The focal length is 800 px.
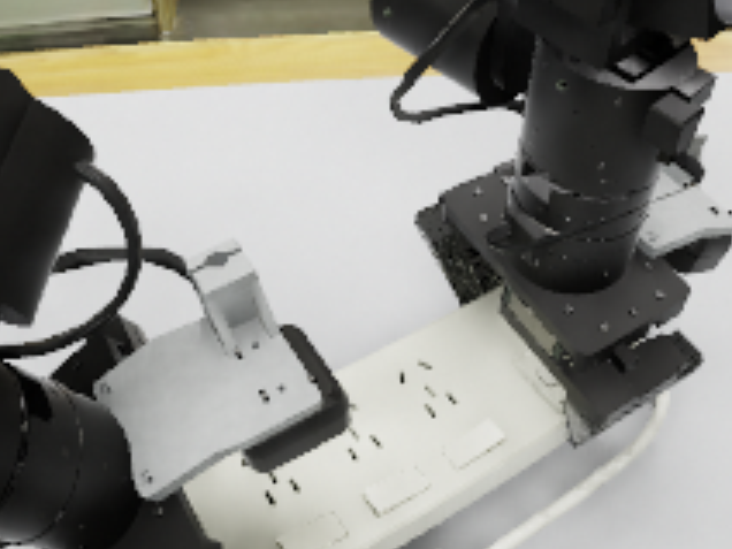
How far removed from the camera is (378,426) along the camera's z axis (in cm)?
37.5

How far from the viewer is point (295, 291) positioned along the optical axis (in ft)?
1.517

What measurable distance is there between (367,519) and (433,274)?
17.3 cm

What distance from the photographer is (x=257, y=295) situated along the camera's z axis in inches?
10.57

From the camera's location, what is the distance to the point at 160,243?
0.485 meters

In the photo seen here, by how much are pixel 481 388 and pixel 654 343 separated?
9.4cm

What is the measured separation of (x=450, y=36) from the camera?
209 mm

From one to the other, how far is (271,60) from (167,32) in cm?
117.0

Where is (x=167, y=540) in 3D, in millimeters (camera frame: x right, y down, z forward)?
(-66, 89, 252)

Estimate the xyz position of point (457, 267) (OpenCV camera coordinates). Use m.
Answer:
(0.046, -0.003, 0.398)

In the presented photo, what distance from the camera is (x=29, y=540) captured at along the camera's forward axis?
0.234m

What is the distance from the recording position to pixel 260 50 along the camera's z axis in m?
0.655

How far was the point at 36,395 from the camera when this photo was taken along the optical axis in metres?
0.240

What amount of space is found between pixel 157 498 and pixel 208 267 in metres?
0.079

